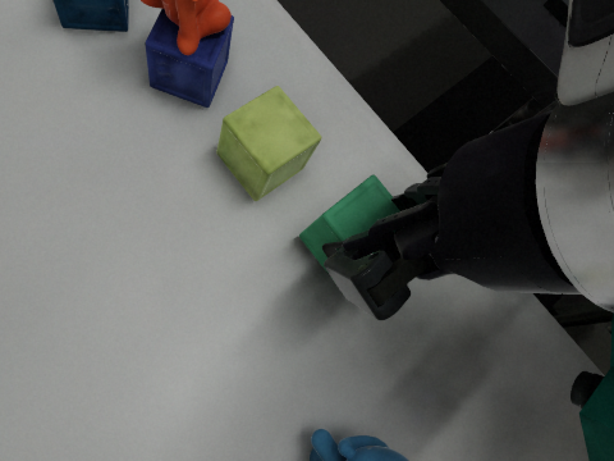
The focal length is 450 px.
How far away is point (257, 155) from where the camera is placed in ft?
1.041

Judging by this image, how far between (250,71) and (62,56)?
0.158 m

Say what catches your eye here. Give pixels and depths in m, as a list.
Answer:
- light green block [274, 127]: 0.329 m
- dark blue block [191, 80]: 0.350 m

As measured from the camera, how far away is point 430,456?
0.341m

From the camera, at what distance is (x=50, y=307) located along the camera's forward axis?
11.82 inches

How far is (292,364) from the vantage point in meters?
0.334

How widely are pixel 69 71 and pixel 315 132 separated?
8.29 inches

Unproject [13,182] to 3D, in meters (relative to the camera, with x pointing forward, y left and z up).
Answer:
(0.318, 0.218, 0.036)

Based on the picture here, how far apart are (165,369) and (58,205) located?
145mm

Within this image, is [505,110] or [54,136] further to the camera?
[505,110]

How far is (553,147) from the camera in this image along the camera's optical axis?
0.152m

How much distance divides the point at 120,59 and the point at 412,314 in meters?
0.325

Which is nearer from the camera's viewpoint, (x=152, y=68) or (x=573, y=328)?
(x=152, y=68)

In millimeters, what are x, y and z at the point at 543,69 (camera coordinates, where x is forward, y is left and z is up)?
(346, -174, 119)

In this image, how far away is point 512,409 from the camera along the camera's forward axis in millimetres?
371

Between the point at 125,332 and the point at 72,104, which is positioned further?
the point at 72,104

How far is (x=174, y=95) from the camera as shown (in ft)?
1.220

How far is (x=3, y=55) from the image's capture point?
0.345 meters
